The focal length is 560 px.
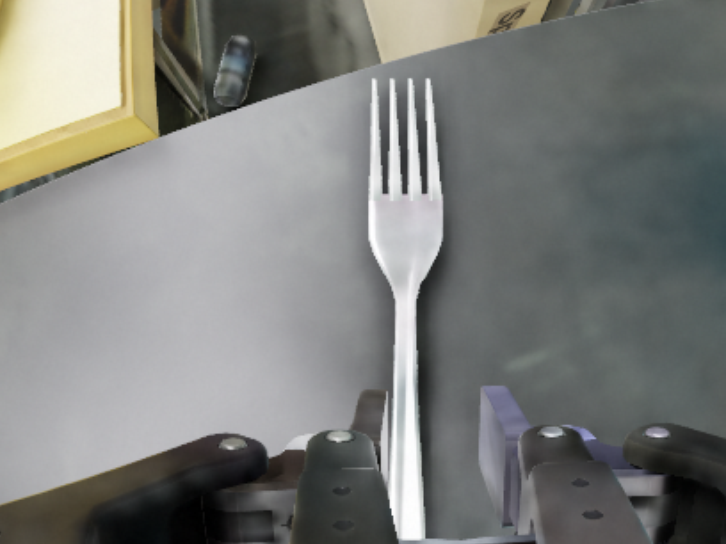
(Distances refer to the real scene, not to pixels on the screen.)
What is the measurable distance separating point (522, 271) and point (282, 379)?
0.08m

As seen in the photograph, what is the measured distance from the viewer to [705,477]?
0.07 m

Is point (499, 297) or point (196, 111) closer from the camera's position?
point (499, 297)

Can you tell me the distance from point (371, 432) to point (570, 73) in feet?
0.47

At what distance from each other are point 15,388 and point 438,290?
0.508ft

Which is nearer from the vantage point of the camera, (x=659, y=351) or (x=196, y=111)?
(x=659, y=351)

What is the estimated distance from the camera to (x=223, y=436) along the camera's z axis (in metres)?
0.10

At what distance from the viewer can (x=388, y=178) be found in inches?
6.94

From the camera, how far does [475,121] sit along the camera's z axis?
17.7cm

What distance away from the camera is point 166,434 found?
170 millimetres

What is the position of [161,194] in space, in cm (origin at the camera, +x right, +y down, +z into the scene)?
(-6.9, -2.5, 18.0)

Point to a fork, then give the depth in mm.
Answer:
(399, 217), 170 mm

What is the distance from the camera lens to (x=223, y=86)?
2.973ft

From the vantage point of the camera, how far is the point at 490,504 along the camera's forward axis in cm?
16.1

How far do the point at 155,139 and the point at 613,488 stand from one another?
17.5cm

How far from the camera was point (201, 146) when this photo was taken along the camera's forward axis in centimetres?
18.1

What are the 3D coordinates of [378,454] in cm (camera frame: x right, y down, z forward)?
(0.3, 3.5, 10.4)

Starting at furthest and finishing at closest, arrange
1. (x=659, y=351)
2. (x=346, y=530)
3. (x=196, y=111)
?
(x=196, y=111) → (x=659, y=351) → (x=346, y=530)
